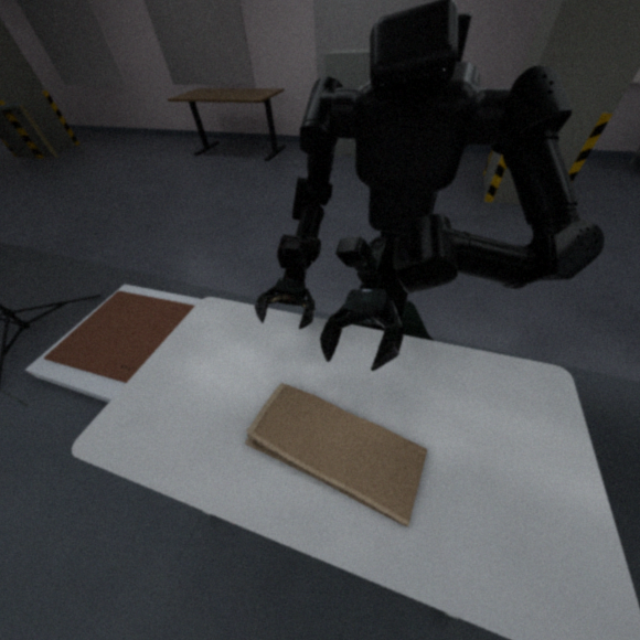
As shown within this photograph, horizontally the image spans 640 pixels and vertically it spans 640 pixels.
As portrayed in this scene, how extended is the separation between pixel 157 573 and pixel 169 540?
0.109m

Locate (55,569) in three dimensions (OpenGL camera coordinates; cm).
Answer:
(-110.6, -105.3, -111.8)

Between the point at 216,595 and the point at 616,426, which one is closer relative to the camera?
the point at 216,595

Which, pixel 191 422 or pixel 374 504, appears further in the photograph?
pixel 191 422

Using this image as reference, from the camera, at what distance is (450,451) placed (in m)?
0.613

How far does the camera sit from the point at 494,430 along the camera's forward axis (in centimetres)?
63.9

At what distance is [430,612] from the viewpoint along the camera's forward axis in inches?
37.66

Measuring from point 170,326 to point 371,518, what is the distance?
71.43 inches

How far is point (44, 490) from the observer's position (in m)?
1.335

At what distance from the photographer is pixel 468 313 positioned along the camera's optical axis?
1.962 meters

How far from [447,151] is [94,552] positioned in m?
1.935

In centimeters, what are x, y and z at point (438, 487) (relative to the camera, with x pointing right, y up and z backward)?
(25.2, -35.9, -56.5)

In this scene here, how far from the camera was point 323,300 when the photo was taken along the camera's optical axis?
84.58 inches

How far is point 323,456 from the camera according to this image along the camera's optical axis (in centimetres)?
60.3

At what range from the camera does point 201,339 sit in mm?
902

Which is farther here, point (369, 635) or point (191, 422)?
point (369, 635)

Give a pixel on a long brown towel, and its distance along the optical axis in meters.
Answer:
[382,480], 0.568 meters

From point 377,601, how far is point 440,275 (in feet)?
4.109
